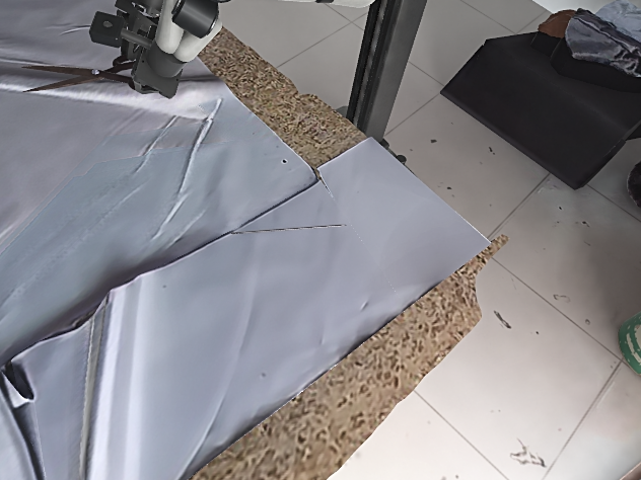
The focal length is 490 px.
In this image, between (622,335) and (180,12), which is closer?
(180,12)

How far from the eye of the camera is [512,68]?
79.15 inches

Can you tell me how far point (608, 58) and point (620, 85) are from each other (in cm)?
13.1

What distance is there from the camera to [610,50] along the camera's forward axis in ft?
6.078

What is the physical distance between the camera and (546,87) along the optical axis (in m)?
1.956

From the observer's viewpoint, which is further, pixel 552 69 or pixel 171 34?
pixel 552 69

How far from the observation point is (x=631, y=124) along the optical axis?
1855 millimetres

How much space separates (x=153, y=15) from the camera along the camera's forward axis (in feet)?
2.812

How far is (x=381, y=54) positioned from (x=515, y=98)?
967 mm

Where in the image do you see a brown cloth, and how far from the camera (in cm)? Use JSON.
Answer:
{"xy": [554, 23], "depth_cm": 192.7}

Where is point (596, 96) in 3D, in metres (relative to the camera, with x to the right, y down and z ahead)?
(1.048, -0.543, 1.913)

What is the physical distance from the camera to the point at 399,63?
4.697ft

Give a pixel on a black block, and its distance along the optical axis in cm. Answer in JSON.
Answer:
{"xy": [550, 127], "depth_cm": 204.1}

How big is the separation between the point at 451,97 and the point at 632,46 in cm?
69.1

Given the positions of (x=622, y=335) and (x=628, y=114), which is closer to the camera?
(x=622, y=335)

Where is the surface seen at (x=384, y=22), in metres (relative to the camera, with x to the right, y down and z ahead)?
(0.169, -0.574, 1.314)

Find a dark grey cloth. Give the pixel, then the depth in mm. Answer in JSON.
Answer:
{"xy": [596, 48], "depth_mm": 1858}

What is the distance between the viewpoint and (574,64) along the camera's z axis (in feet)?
6.236

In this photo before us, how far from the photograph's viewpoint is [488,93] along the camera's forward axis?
84.75 inches

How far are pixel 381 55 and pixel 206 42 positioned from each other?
756 mm
